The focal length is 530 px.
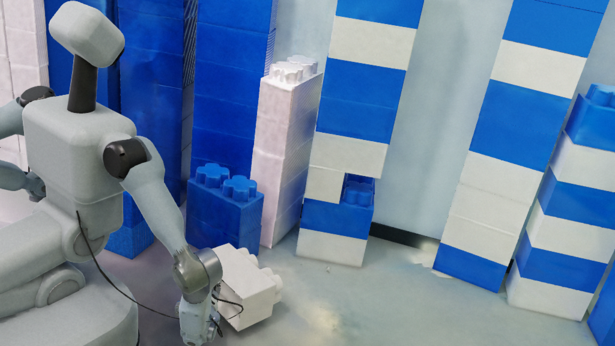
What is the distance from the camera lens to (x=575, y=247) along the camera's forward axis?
6.909 ft

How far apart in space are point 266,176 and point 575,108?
1244 millimetres

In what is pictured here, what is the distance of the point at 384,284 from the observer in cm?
227.9

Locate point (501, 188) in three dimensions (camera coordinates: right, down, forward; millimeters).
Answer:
(792, 62, 2158)

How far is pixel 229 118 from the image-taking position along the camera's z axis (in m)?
2.283

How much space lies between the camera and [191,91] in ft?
7.938

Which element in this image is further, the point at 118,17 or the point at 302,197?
the point at 302,197

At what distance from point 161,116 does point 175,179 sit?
31.9 centimetres

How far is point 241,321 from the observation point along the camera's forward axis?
184.1cm

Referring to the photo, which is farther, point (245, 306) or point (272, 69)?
point (272, 69)

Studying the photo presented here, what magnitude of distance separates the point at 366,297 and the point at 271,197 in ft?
1.894

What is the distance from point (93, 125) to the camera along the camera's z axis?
4.576ft

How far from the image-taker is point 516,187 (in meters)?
2.131

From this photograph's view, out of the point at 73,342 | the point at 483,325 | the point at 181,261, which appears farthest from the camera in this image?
the point at 483,325

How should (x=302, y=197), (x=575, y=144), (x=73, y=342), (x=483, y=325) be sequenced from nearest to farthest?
(x=73, y=342), (x=575, y=144), (x=483, y=325), (x=302, y=197)

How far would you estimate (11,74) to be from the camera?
7.812 ft

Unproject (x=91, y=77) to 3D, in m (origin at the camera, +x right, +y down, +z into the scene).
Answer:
(-0.584, -0.257, 1.432)

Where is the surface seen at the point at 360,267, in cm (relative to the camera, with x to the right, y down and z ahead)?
(23.6, 41.8, 235.3)

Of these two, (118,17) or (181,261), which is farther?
(118,17)

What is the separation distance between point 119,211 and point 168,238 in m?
0.344

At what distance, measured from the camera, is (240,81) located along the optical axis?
2202 millimetres

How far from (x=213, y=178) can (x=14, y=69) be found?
1.049m

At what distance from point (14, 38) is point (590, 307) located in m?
2.740
